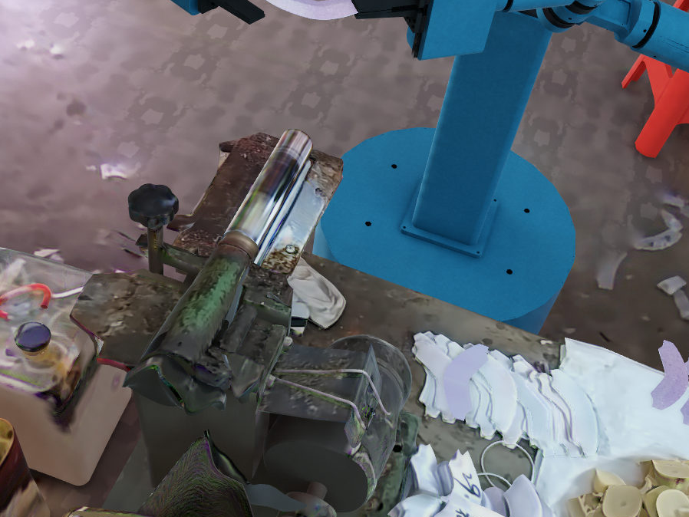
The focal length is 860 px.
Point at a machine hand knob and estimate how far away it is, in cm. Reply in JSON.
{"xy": [145, 204], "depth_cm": 77.2}
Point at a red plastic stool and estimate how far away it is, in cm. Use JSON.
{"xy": [677, 88], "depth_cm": 233.8}
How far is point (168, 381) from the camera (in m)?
0.733
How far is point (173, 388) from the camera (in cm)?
73.5
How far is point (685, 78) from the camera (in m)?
2.311
